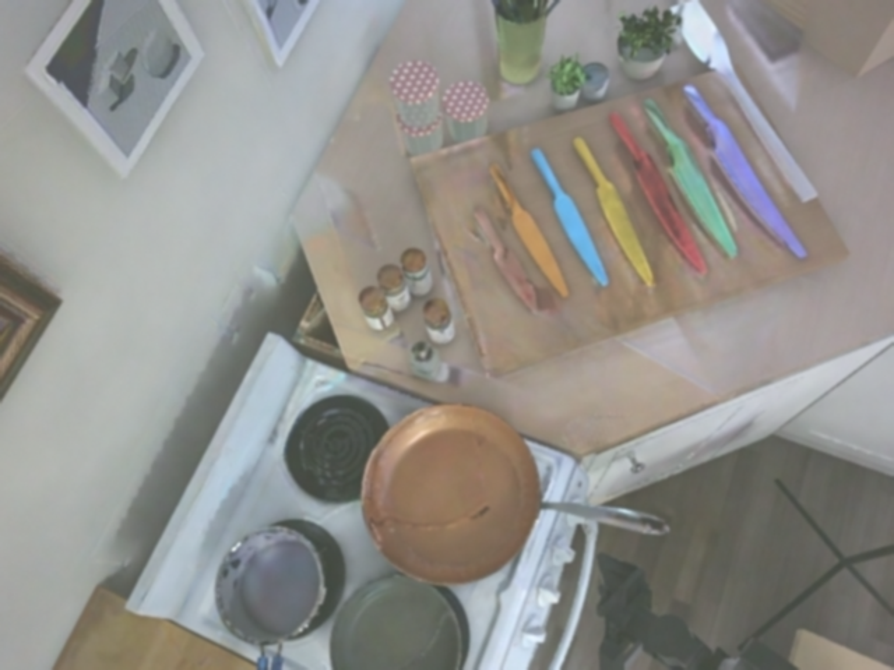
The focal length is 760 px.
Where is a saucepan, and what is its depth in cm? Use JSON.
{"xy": [260, 603], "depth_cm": 124.3}
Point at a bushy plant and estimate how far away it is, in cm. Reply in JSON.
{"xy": [648, 39], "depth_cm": 148.9}
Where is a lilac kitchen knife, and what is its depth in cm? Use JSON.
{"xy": [749, 191], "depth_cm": 140.8}
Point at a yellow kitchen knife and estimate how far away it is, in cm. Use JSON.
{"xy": [622, 229], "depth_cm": 140.1}
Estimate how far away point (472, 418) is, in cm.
129.3
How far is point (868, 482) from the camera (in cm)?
209.4
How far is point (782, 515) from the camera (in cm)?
208.1
